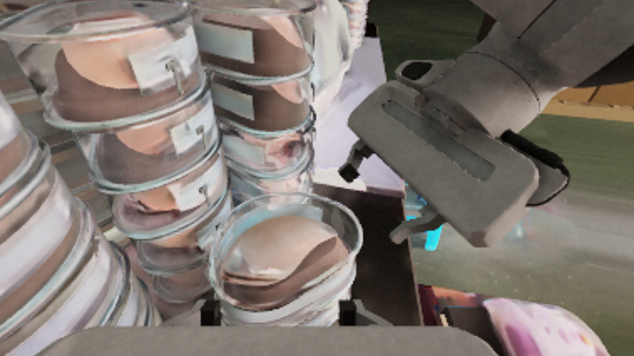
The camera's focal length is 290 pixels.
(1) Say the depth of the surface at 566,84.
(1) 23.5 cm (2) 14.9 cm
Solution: 1
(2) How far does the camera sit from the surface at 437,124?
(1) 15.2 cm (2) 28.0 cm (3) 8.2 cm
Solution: 2
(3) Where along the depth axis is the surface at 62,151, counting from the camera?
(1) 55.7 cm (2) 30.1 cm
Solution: 2
